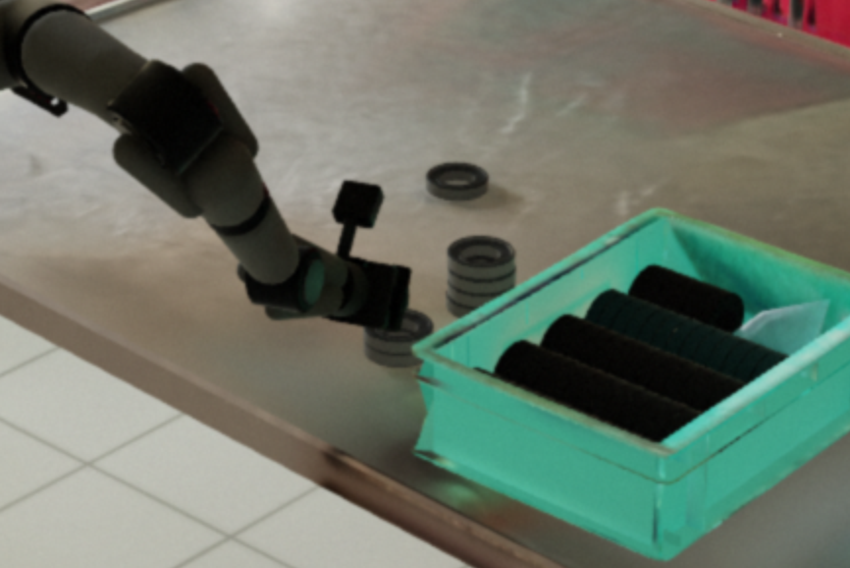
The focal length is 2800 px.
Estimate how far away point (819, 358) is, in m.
2.707
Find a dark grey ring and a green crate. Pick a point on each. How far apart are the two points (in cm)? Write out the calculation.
Dark grey ring: pixel (485, 272), depth ≈ 300.3 cm
Green crate: pixel (664, 482), depth ≈ 255.7 cm
Gap in the image plane ≈ 23.8 cm
Depth gap = 300.3 − 255.7 = 44.6 cm
Total distance = √(gap in the image plane² + depth gap²) = √(23.8² + 44.6²) = 50.6 cm
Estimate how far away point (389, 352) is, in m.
2.934
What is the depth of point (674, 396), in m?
2.752
